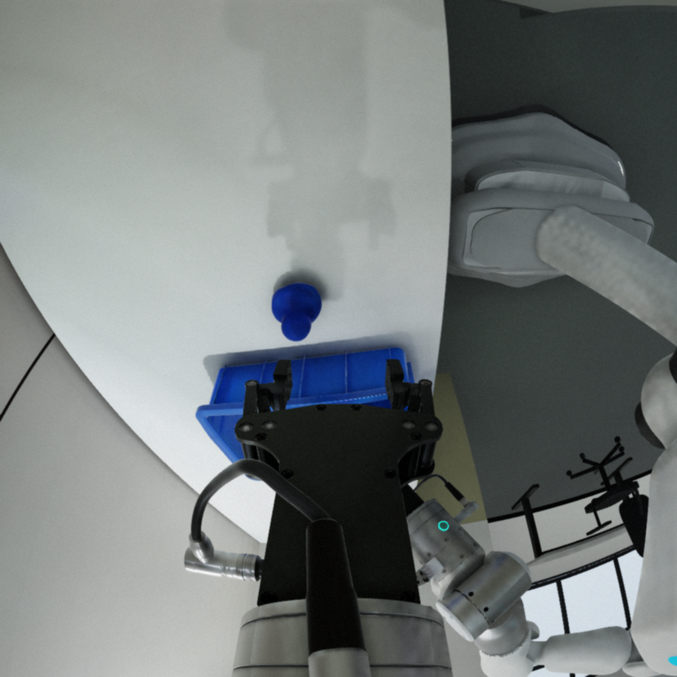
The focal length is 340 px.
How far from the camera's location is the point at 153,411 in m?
0.467

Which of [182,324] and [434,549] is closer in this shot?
[434,549]

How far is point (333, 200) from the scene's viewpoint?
0.260 m

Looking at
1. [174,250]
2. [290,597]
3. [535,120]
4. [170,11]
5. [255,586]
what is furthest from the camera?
[255,586]

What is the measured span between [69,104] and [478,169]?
34.44 inches

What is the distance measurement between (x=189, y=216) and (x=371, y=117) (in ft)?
0.568

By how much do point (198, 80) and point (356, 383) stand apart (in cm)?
31.0

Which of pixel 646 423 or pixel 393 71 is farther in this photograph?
pixel 646 423

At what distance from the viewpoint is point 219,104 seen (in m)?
0.201

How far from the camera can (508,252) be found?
0.769m

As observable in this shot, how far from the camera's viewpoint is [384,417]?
0.479 feet

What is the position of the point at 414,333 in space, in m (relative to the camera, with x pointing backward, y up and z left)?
(-0.358, 0.005, -0.081)

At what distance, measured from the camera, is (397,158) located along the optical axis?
9.24 inches

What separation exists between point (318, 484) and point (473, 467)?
4.067ft

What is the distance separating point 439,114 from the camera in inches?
8.19

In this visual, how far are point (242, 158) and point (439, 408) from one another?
1326mm

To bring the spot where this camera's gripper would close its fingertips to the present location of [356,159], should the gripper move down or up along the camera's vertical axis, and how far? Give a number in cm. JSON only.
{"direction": "up", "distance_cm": 16.1}

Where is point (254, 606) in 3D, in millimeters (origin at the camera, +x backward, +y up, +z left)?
(-845, -881, 277)

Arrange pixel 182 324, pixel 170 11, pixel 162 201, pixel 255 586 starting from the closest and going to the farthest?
pixel 170 11 < pixel 162 201 < pixel 182 324 < pixel 255 586

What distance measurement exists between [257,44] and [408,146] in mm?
139

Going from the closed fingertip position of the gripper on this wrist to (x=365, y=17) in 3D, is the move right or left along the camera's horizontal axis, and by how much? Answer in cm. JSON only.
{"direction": "right", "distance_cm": 1.9}

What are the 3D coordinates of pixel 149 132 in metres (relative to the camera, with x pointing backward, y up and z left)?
(-0.209, 0.167, 0.154)

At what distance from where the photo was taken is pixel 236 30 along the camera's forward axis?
0.162 meters

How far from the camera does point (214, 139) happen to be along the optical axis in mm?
220

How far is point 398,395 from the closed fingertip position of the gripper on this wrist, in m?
0.044

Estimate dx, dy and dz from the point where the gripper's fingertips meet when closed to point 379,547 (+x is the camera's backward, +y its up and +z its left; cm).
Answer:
(11.9, -3.9, -1.2)

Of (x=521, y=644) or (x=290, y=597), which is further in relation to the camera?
(x=521, y=644)
